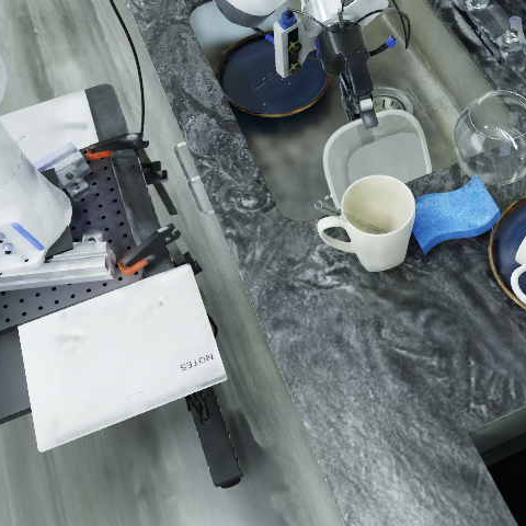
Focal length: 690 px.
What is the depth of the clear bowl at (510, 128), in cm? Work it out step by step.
Actual size ≈ 13.1 cm
Edges: (498, 91), (498, 185)
Apparent size = 185 - 91 = 94 px
Depth = focal length * actual size / apparent size = 690 * 13.1 / 94 = 96.2 cm
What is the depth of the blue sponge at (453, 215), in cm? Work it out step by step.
Actual size ≈ 6.8 cm
Edges: (444, 192), (462, 237)
Apparent size = sqrt((462 - 444)^2 + (237 - 192)^2) = 48 px
Depth = focal length * actual size / apparent size = 690 * 6.8 / 48 = 97.8 cm
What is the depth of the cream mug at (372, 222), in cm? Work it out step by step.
Actual size ≈ 11.7 cm
Edges: (353, 253), (400, 181)
Apparent size = sqrt((400 - 353)^2 + (253 - 181)^2) = 86 px
Depth = focal length * actual size / apparent size = 690 * 11.7 / 86 = 93.9 cm
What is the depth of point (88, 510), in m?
1.65
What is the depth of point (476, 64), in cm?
112.0
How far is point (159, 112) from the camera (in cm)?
227.9
